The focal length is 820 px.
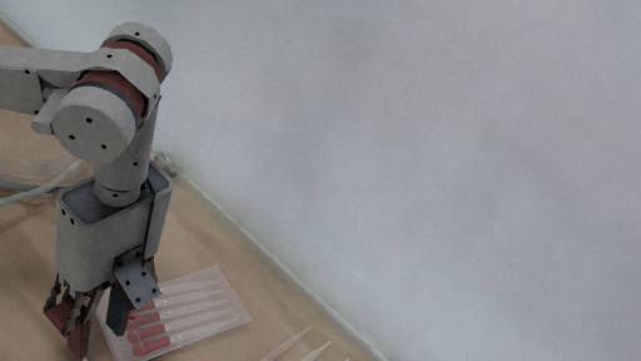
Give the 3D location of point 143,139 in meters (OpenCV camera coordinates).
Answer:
(-0.124, -0.028, 0.572)

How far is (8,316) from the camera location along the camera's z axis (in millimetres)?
800

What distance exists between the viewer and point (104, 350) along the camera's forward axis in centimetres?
80.2

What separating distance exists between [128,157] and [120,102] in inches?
4.10

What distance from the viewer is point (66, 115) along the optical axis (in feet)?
1.554

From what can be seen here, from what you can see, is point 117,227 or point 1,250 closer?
point 117,227

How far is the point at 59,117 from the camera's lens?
18.71 inches

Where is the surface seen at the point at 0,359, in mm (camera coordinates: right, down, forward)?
(-300, 167, 767)

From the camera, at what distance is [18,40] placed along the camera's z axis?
1.089 metres

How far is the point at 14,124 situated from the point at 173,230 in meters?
0.239

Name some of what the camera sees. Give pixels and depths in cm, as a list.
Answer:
- grey cable [68, 173]: 90.0 cm

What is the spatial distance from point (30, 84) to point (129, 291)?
0.212 metres

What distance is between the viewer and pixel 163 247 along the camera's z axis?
2.985ft

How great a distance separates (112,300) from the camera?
748 millimetres

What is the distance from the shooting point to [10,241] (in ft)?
2.831

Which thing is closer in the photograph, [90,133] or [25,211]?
[90,133]

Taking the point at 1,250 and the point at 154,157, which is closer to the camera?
the point at 1,250

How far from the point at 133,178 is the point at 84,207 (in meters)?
0.045
